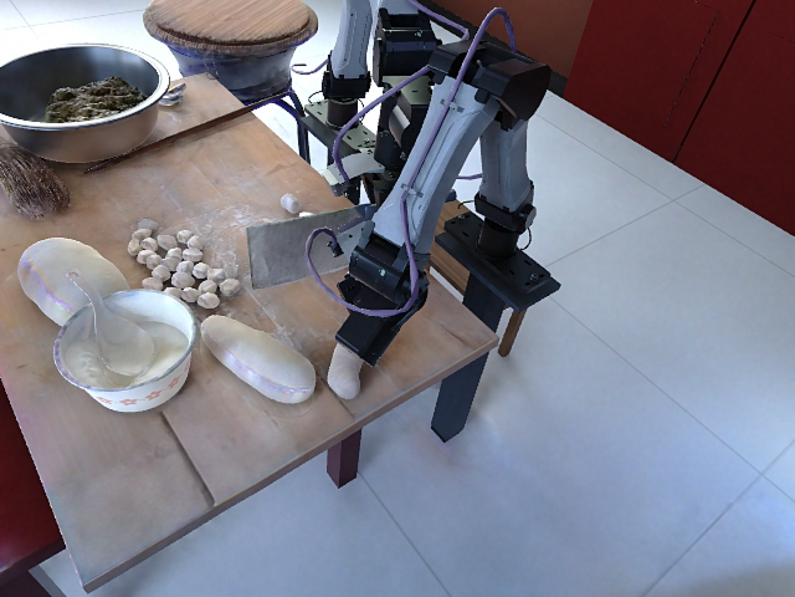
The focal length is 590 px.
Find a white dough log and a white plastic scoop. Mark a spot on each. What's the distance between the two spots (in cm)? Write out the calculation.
White dough log: at (260, 356), depth ~ 80.4 cm
White plastic scoop: at (114, 333), depth ~ 79.7 cm
Difference across the image ~ 19.7 cm
Depth difference = 80.4 - 79.7 = 0.7 cm
Total distance = sqrt(difference across the image**2 + depth difference**2) = sqrt(19.7**2 + 0.7**2) = 19.7 cm
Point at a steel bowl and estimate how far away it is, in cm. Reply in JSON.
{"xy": [26, 107], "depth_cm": 118.9}
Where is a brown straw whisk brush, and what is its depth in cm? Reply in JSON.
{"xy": [32, 179], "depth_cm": 101.9}
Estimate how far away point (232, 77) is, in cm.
151.9
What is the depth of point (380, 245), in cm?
66.0
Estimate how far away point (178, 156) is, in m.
1.176
